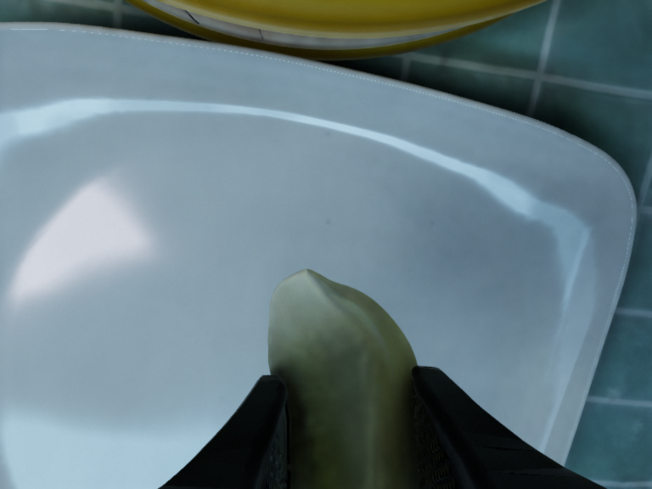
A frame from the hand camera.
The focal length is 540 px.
How far away does pixel column 193, row 339 sit from the point where this was shot? Answer in m.
approximately 0.191 meters
What's the depth of pixel column 85, row 13 in this frame? Answer in m.
approximately 0.169 meters
What distance separates pixel column 261, row 323 from the camera? Answer in m.
approximately 0.192 meters
How far from the camera would you say pixel column 130, row 267 is? Answer in m.
approximately 0.183 meters
how far away is pixel column 609, row 143 from the camera in this shot
Answer in m.
approximately 0.193 meters
what depth is pixel column 143, row 152 at
Answer in m.
approximately 0.174 meters
How far does pixel column 532, row 26 lie from the point of view of this shot? Answer in m.
approximately 0.181 meters
What's the length of the vector from pixel column 193, row 339 to pixel column 143, row 152? Answer in m.
approximately 0.067 meters
